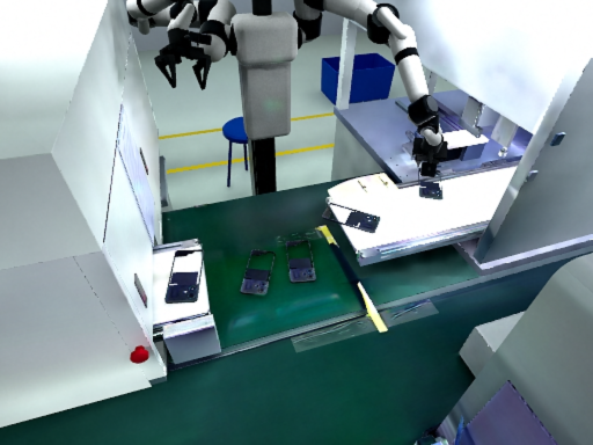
Measured from the camera, the white machine belt @ 203,305 is 86.5cm away.
Looking through the camera, the cream slotted guide plate @ 350,190 is about 119.8cm away.
Between the long white flat platform @ 404,208 and point 197,39, the one closer to the camera is point 197,39.
